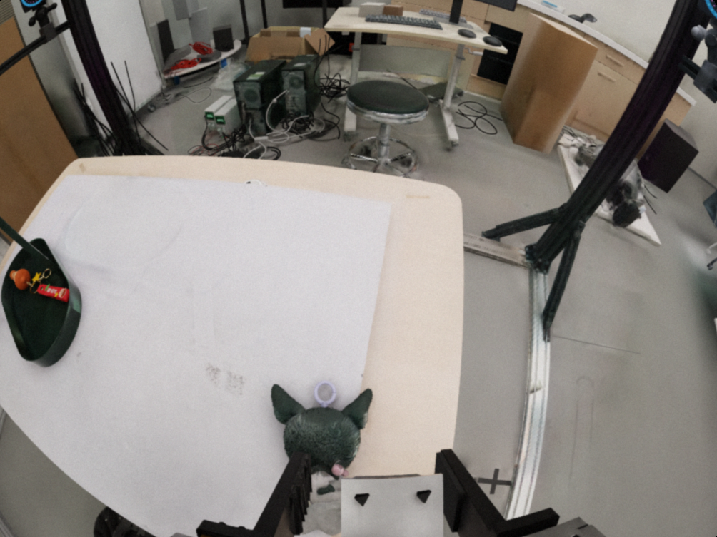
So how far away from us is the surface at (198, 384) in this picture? 11.6 inches
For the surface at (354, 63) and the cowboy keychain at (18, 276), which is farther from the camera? the surface at (354, 63)
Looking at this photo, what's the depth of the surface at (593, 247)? 49.2 inches
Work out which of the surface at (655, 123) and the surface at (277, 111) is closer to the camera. the surface at (655, 123)
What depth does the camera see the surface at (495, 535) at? 2.8 inches
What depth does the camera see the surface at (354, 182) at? 19.6 inches
